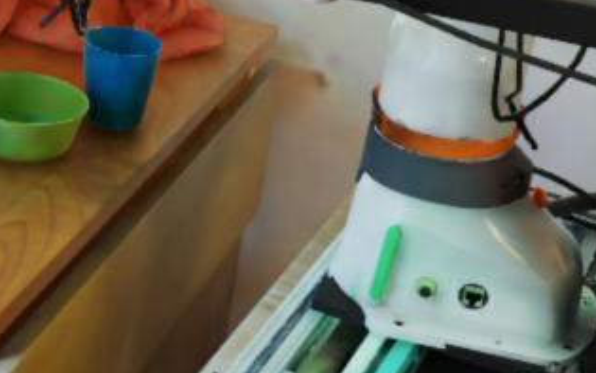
point [42, 364] camera range (cm) = 129
the green bowl near [29, 120] camera range (cm) = 151
the blue cup near [123, 82] camera range (cm) = 150
point [545, 142] camera range (cm) = 191
point [472, 105] camera range (cm) = 119
point [216, 339] camera range (cm) = 201
closer: point [439, 211] or point [33, 307] = point [439, 211]
d(the blue cup near [123, 82], the green bowl near [29, 120]) (cm) = 10
